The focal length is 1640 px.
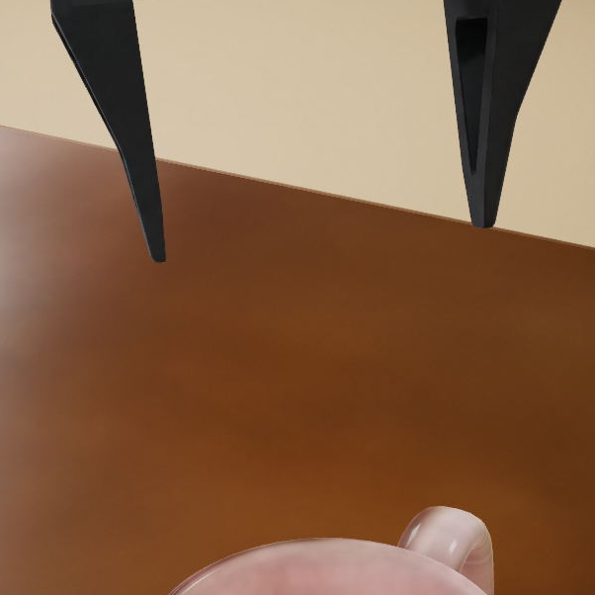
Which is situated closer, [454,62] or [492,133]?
[492,133]

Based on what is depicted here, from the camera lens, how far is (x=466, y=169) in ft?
1.56

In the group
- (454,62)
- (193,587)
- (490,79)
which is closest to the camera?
(193,587)

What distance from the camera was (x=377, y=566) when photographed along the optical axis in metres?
0.42

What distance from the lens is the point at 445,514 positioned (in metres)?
0.45

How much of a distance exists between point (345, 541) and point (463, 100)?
0.440 feet

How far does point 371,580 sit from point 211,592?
4.3 centimetres

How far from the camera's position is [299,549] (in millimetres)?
425

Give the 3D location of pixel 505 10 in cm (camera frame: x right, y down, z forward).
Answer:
(5.5, -7.5, 43.2)

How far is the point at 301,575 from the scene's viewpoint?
1.406ft

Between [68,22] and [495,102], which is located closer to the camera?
[68,22]

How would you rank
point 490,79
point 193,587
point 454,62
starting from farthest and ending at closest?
point 454,62
point 490,79
point 193,587

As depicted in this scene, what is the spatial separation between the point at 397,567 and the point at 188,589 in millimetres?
55

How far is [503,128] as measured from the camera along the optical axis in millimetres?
448

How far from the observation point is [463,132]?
0.48 m

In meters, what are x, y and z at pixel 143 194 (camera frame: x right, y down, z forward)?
(-0.041, -0.028, 0.439)

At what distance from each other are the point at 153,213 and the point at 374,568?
0.11 metres

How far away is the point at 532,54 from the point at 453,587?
142mm

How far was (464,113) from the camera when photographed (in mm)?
474

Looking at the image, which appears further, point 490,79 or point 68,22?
point 490,79

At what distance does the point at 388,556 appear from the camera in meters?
0.42

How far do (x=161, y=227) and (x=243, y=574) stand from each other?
0.314 feet

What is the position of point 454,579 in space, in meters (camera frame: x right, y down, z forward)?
(0.039, 0.071, 0.413)
